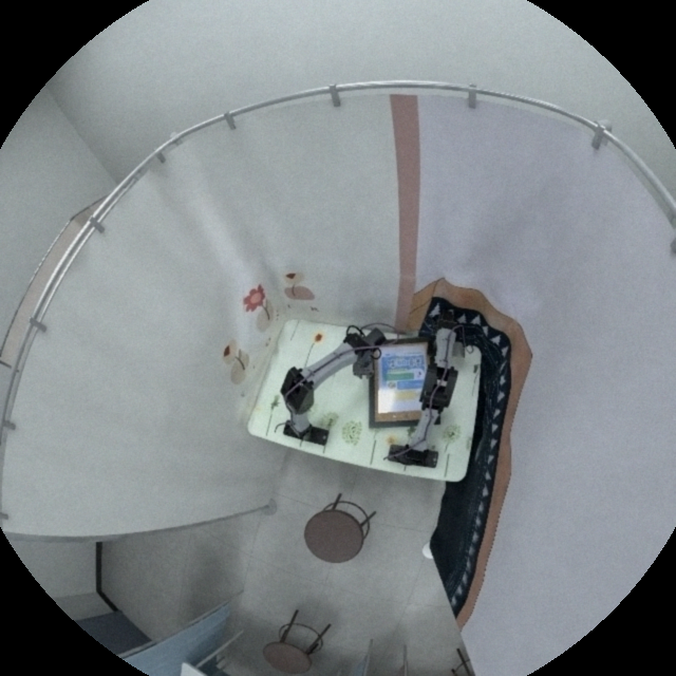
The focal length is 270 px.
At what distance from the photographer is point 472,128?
0.345 meters

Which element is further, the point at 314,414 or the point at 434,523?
the point at 434,523

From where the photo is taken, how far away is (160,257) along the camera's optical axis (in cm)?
58.1

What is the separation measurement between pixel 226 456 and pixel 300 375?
0.631 m

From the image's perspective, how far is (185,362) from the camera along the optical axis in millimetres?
731

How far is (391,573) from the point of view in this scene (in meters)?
1.278

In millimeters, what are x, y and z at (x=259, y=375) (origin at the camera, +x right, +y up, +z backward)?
(-372, -177, -1216)

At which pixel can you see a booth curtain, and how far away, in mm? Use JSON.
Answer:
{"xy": [390, 254], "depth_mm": 741}

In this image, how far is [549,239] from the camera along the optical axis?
46.3 centimetres

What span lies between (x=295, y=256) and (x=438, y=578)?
209.3cm

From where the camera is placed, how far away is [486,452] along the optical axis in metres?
0.797

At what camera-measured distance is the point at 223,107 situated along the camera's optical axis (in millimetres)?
1090

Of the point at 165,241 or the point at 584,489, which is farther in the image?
the point at 165,241

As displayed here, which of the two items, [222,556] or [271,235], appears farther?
[222,556]

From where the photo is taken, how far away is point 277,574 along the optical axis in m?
1.388

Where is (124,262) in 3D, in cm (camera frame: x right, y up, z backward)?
(-51.8, 18.3, -48.2)

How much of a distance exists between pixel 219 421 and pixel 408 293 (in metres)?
0.867

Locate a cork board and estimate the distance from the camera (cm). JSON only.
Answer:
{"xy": [376, 419], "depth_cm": 106.6}

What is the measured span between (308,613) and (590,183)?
257.9 cm
